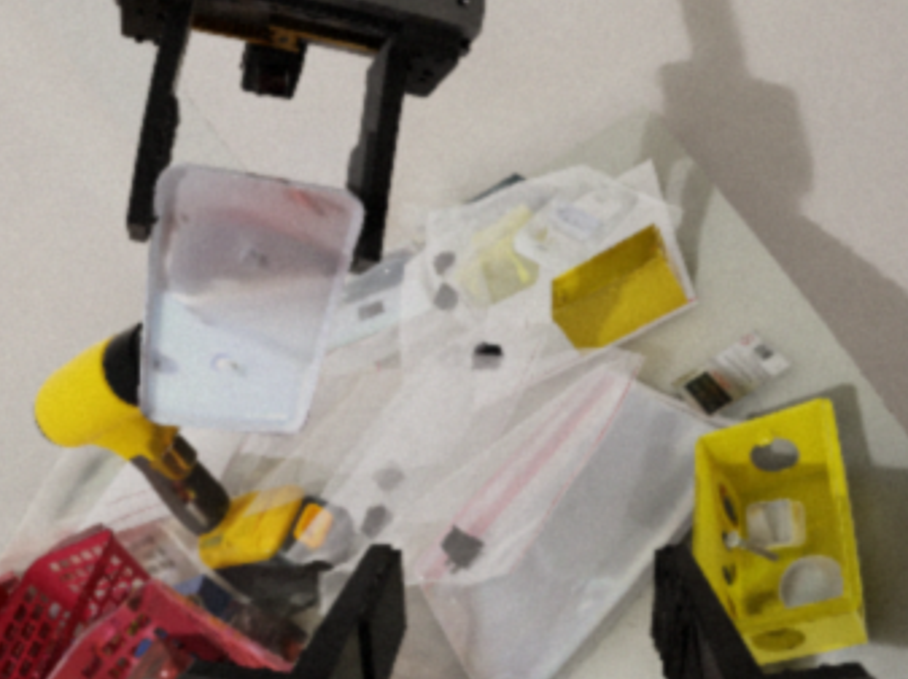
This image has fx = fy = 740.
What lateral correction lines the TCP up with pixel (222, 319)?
left 11.0 cm

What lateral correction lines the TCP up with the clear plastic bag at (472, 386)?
left 3.6 cm

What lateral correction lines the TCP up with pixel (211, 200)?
left 10.2 cm

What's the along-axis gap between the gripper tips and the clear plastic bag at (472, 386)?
25.4 cm

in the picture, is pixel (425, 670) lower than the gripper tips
yes

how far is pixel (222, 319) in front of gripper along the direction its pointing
5.0 cm

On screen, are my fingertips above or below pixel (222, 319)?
below

